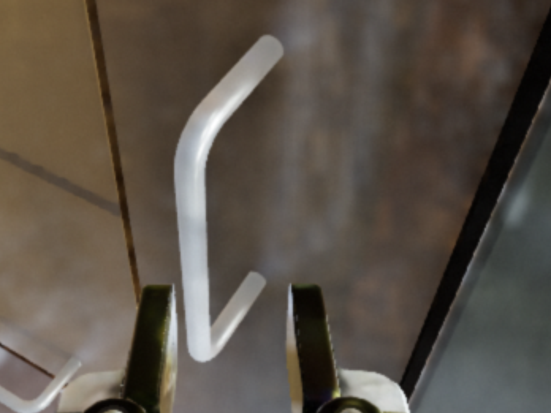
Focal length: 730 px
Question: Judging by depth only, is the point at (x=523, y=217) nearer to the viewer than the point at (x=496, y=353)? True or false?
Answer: true

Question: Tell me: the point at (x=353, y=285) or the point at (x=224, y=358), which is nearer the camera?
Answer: The point at (x=353, y=285) is in front.

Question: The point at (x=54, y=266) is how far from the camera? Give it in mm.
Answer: Close to 321 mm.

